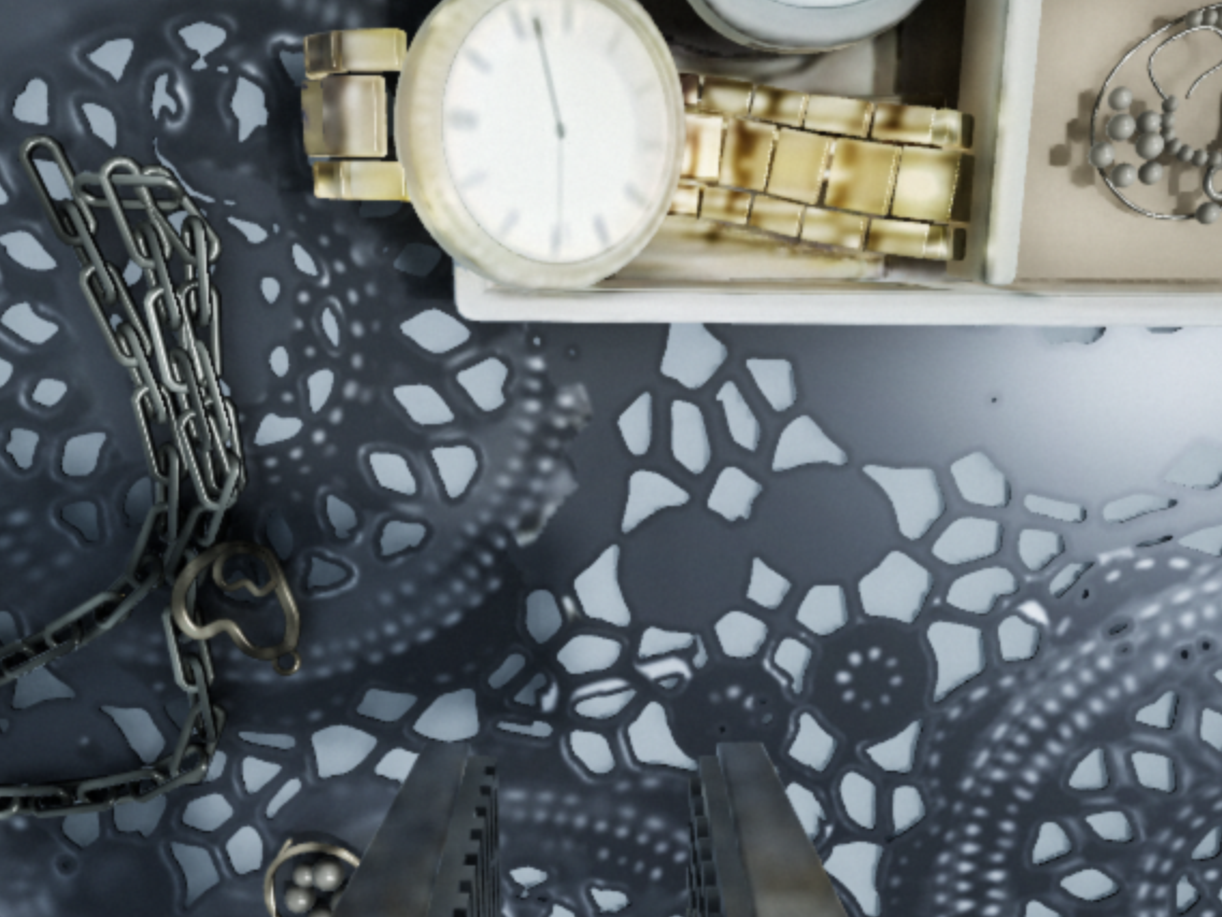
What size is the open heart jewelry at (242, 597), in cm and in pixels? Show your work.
Actual size ≈ 2.0 cm
Opposite edges: (180, 572), (301, 622)
Size in pixels = √((301 - 180)² + (622 - 572)²) = 131 px
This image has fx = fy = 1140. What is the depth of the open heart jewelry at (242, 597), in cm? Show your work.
Distance = focal length · actual size / size in pixels = 1140 · 2.0 / 131 = 17.4 cm
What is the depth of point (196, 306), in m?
0.170
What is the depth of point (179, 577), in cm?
17.7
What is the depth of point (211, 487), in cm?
17.5
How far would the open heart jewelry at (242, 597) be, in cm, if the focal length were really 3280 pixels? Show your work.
Distance = focal length · actual size / size in pixels = 3280 · 2.0 / 131 = 50.1 cm
